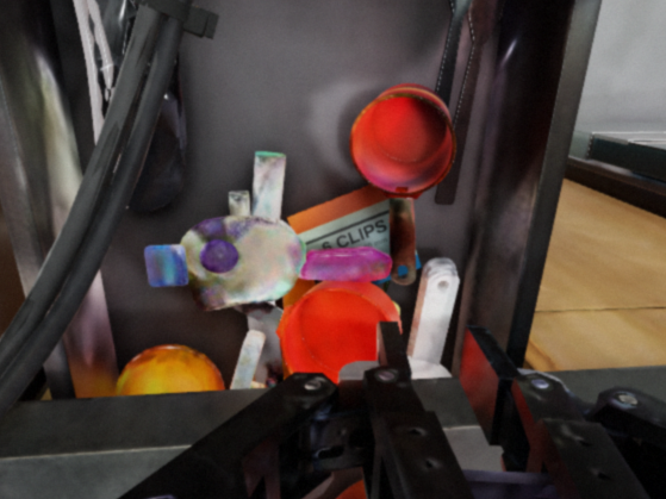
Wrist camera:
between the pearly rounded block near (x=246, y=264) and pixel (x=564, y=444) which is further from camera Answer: pearly rounded block near (x=246, y=264)
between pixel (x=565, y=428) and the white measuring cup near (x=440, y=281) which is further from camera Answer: white measuring cup near (x=440, y=281)
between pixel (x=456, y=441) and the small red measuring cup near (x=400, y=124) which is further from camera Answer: small red measuring cup near (x=400, y=124)
